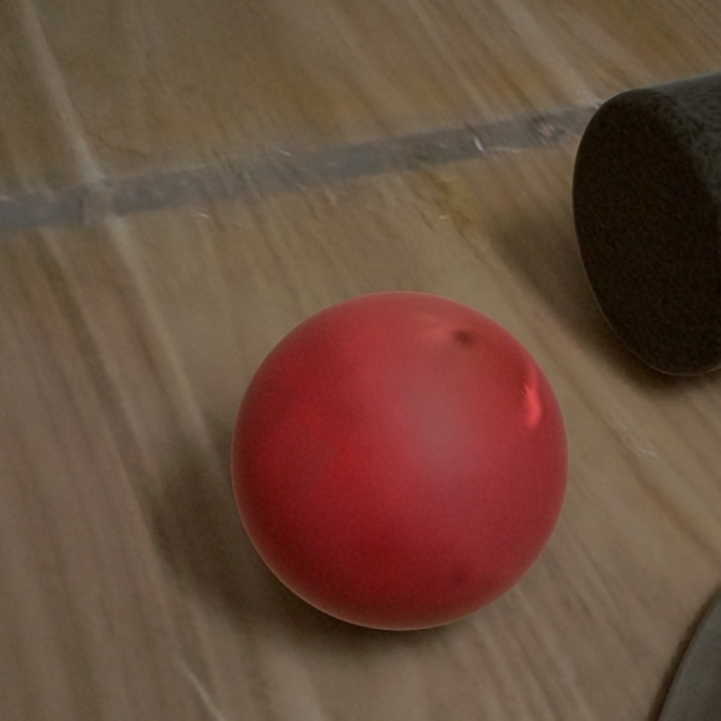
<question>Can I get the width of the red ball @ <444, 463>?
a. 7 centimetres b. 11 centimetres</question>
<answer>a</answer>
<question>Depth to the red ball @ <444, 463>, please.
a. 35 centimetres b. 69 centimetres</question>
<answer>a</answer>
